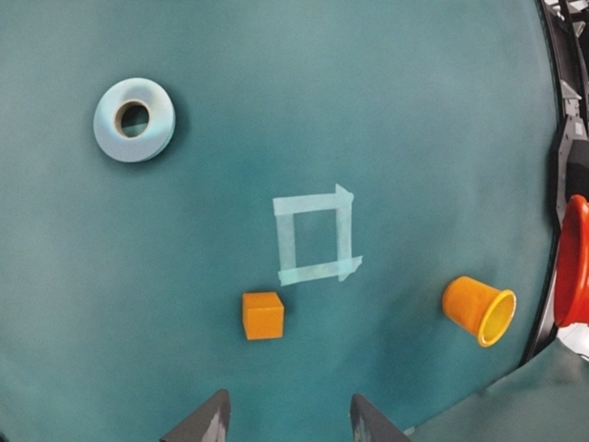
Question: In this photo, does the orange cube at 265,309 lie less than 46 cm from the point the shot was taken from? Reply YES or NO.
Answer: YES.

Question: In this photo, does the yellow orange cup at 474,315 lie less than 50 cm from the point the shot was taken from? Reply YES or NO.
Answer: YES.

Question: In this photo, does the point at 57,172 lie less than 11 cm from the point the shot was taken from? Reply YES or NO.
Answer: NO.

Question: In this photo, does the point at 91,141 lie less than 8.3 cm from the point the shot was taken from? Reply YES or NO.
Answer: NO.

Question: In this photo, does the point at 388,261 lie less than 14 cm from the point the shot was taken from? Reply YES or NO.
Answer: NO.

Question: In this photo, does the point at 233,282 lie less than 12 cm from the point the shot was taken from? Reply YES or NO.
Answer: NO.

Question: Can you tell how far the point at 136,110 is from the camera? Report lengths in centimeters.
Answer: The point at 136,110 appears at a camera distance of 15.9 cm.

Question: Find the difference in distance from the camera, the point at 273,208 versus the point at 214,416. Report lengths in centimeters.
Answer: From the camera, the point at 273,208 is more distant than the point at 214,416 by 12.1 cm.

